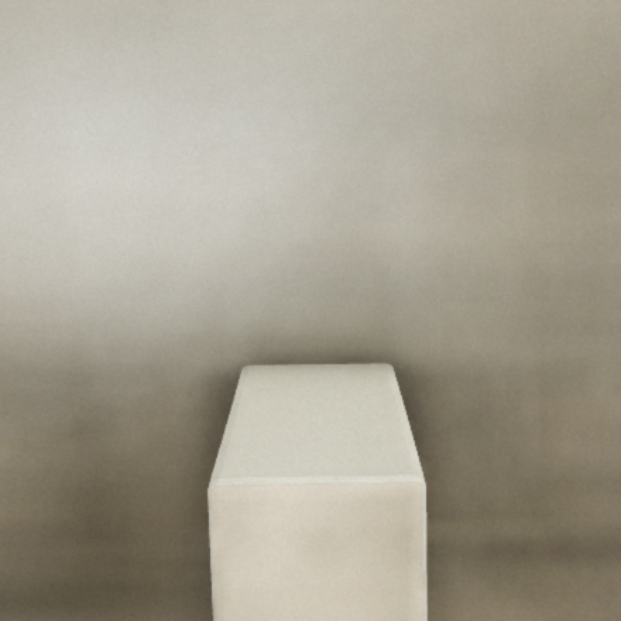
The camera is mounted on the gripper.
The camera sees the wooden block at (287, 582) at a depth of 2.5 in.
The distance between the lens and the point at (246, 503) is 2.5 in.
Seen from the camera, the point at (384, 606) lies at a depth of 2.5 in.
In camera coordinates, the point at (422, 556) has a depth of 2.5 in.
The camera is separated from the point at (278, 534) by 2.5 in.
